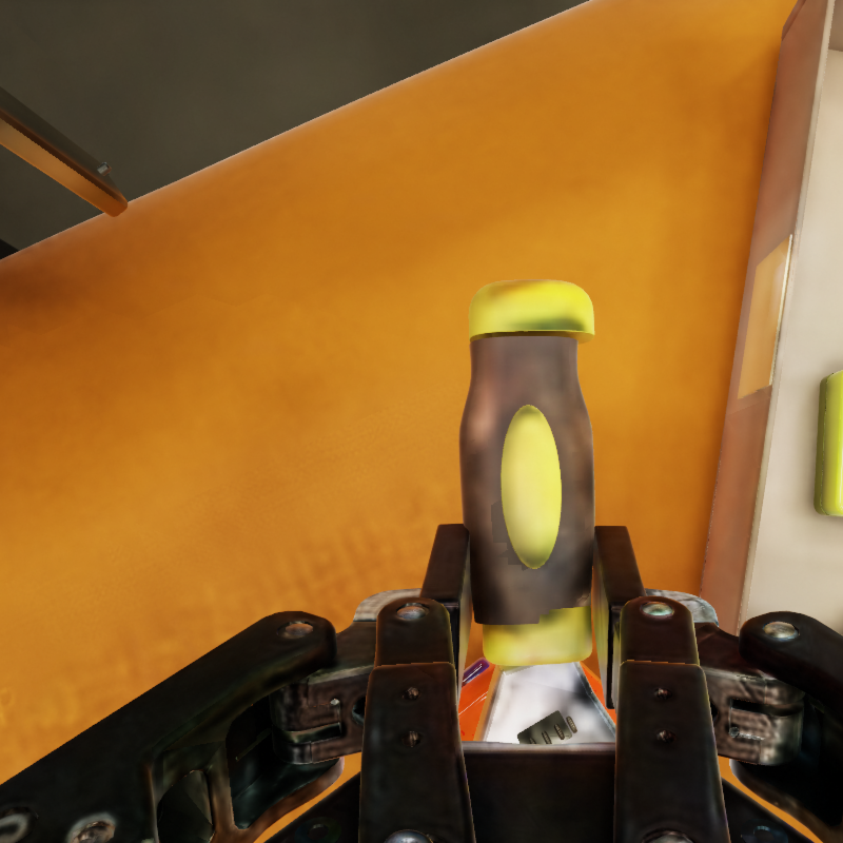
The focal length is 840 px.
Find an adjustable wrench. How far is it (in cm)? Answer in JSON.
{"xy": [533, 367], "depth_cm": 17.4}
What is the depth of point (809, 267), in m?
0.313
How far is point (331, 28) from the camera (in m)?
0.815
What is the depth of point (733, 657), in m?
0.134
